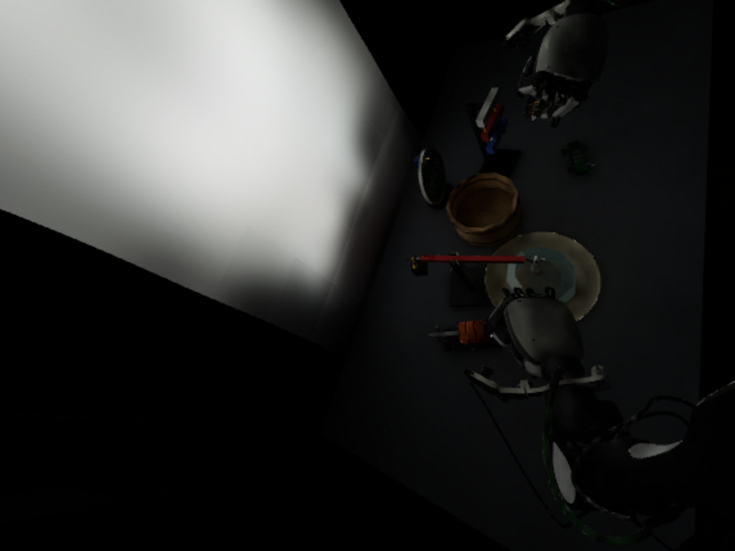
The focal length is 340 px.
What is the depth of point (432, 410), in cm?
67.0
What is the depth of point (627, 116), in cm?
73.4
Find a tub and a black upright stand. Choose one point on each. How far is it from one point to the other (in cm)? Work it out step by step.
Tub: at (477, 203), depth ~ 79.5 cm
Black upright stand: at (468, 289), depth ~ 72.9 cm
Offset in the image plane ~ 19.6 cm
Depth offset = 79.5 - 72.9 = 6.6 cm
Straight-line distance = sqrt(offset in the image plane**2 + depth offset**2) = sqrt(19.6**2 + 6.6**2) = 20.7 cm
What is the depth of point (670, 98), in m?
0.705
